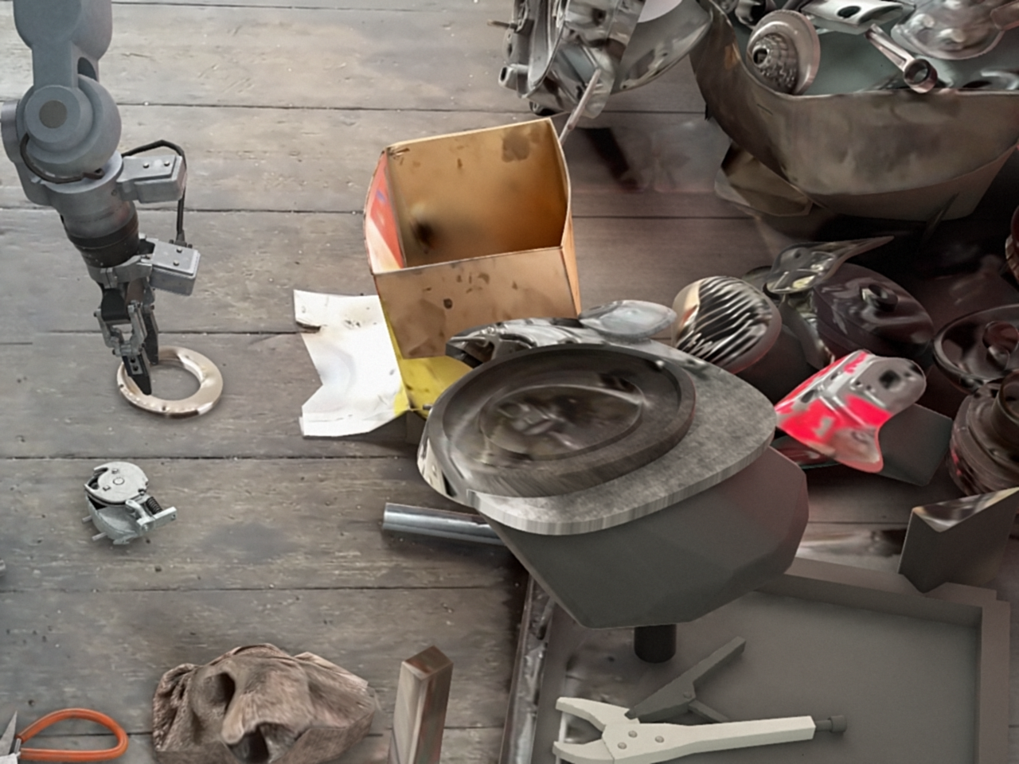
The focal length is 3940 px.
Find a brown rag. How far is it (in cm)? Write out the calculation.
Pixel: (314, 692)
Endpoints: (152, 703), (374, 703)
Span in the image = 374 - 152 = 222 px
Physical span ≈ 19.8 cm
Depth = focal length · physical span / span in the image = 3940 · 19.8 / 222 = 351.4 cm
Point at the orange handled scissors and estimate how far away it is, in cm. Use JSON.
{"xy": [47, 757], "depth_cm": 344.7}
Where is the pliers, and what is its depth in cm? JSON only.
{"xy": [659, 742], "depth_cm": 354.0}
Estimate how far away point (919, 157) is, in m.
4.028
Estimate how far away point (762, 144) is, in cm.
405.1
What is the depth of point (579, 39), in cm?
405.3
